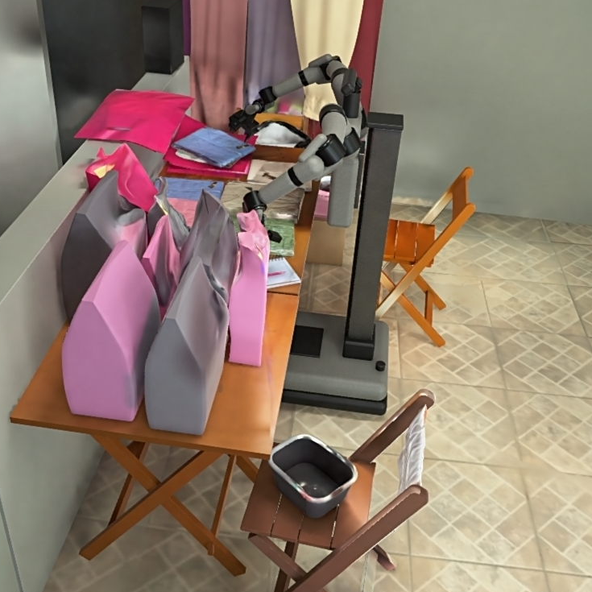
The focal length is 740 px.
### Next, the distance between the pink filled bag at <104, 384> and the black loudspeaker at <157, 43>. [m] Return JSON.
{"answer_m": 1.84}

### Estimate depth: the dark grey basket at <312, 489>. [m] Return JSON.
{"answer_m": 2.16}

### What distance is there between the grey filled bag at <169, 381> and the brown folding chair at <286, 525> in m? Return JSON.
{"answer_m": 0.57}

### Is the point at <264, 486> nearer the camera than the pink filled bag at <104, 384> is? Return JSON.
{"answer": false}

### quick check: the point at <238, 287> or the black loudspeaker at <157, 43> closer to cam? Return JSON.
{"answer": "point at <238, 287>"}

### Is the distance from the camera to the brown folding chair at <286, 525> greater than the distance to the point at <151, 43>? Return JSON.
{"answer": false}

